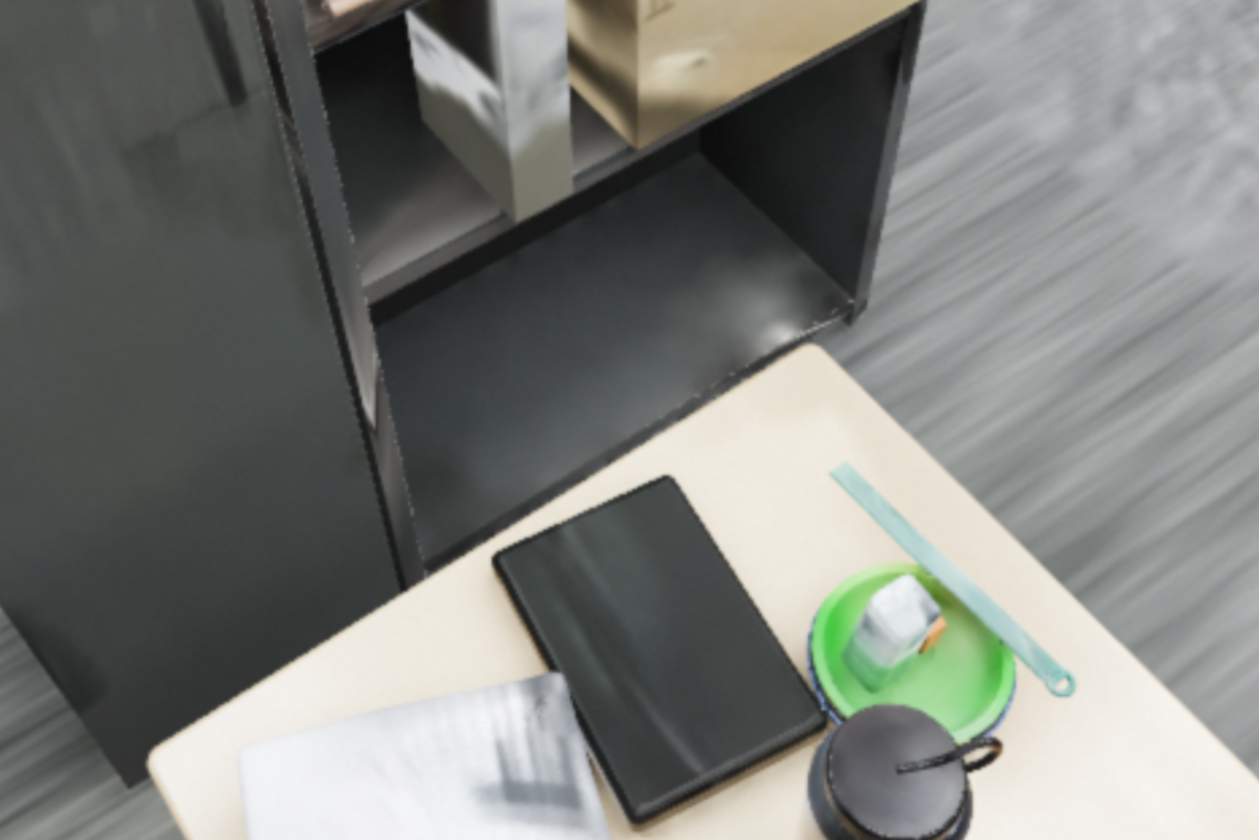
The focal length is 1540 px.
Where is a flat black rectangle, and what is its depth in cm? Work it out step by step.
Position in the image: (647, 644)
Edge pixels: (588, 510), (734, 785)
Size in the image = √((734 - 588)² + (785 - 510)²) = 311 px
Actual size ≈ 21.9 cm
Distance from the camera = focal length · actual size / size in the image = 1540 · 21.9 / 311 = 108.4 cm
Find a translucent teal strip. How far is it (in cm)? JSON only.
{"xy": [882, 509], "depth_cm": 108.1}
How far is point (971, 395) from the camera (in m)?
2.31
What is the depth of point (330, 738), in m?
0.96
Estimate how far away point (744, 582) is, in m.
1.11
